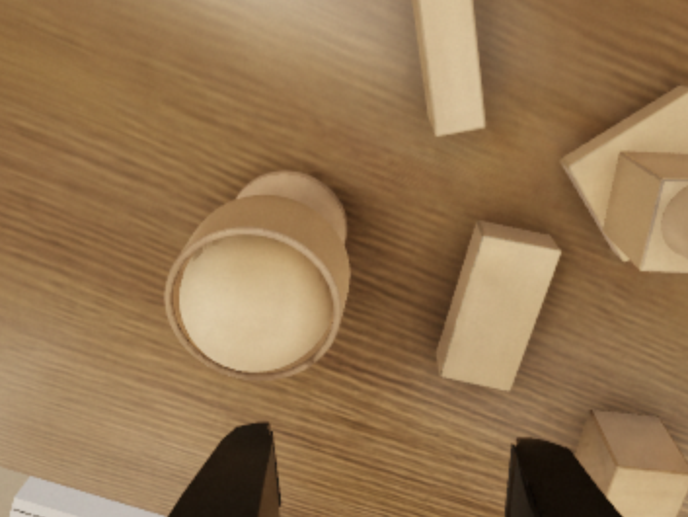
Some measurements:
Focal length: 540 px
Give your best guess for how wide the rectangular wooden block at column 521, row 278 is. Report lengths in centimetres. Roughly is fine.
3 centimetres.
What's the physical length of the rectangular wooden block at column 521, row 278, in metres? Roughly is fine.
0.06 metres.
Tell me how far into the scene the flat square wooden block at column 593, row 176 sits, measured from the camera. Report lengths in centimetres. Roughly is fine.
18 centimetres.
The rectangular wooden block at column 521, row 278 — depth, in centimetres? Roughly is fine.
19 centimetres.
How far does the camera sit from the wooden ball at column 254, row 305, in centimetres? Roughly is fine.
13 centimetres.
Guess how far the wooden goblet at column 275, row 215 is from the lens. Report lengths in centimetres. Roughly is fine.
14 centimetres.
